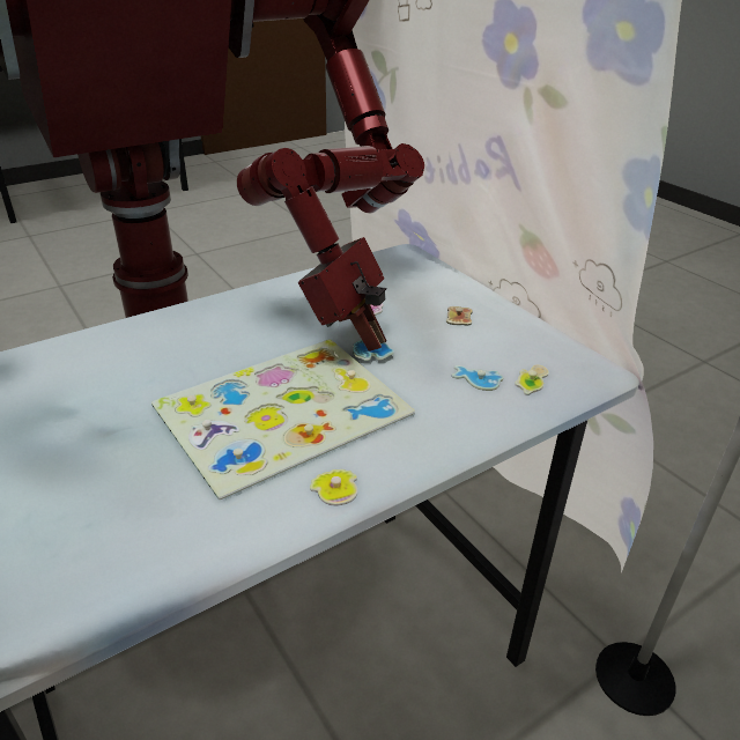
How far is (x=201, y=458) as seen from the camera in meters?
0.84

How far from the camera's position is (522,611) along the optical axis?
4.387 feet

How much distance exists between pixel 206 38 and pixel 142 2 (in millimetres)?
114

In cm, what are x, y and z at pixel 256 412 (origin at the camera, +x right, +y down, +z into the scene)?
(-15.8, 5.8, 92.8)

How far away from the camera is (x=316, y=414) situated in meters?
0.92

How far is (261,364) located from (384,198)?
393 millimetres

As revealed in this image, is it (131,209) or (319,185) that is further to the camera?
(131,209)

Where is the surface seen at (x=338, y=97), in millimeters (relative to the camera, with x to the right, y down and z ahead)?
(-57, -488, 1202)

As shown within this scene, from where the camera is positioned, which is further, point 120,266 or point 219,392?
point 120,266

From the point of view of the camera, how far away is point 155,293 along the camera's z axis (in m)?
1.30

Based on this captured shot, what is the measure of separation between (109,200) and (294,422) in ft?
2.00

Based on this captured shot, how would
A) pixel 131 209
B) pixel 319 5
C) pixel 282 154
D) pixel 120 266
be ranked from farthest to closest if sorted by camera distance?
pixel 120 266, pixel 131 209, pixel 319 5, pixel 282 154

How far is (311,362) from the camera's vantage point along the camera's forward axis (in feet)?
3.38

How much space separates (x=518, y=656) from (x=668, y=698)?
0.31 m

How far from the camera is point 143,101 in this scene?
1059 millimetres

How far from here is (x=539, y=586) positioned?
1282mm

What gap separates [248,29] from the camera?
1.06 meters
